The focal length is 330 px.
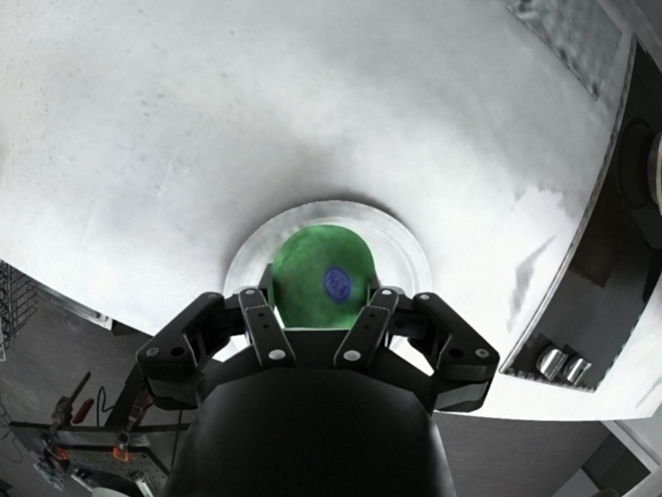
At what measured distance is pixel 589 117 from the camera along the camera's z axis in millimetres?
262

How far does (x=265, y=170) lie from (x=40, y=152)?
0.701 ft

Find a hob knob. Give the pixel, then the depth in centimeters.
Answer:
(579, 365), 34.8 centimeters

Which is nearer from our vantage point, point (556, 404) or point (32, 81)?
point (32, 81)

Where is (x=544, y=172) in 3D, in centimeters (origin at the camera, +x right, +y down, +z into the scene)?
(21.5, -7.6, 27.3)

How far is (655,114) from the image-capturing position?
26.9 centimetres

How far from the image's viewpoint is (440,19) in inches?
8.58

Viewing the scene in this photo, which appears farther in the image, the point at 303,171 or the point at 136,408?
the point at 136,408

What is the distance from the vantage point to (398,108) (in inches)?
9.38

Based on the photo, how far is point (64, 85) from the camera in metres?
0.188

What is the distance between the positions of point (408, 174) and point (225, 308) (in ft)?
0.588

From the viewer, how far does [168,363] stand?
103mm

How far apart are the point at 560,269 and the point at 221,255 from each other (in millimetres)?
355

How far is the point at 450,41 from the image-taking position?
22.5 cm

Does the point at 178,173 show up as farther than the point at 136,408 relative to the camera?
No

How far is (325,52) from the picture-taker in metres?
0.217

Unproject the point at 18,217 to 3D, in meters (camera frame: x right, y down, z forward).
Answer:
(-0.302, -0.029, 0.211)

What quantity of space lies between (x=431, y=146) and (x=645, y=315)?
1.813 feet

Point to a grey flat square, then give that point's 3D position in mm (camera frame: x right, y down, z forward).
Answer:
[563, 22], at (247, -238, 224)
